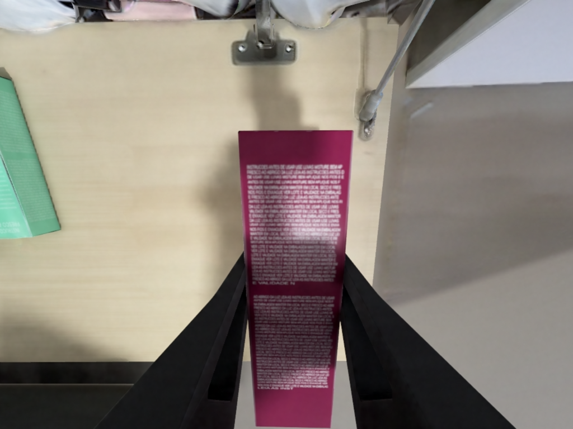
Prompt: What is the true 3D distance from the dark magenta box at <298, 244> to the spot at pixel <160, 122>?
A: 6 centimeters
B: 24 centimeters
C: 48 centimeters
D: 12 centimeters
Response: B

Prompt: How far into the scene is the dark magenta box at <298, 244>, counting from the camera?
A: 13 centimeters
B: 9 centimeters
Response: B

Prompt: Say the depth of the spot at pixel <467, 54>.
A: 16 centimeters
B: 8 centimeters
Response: A

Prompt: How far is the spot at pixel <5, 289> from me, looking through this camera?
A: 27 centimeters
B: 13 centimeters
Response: A

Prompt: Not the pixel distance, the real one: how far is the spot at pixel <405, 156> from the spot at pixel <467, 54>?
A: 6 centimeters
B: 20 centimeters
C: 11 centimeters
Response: C

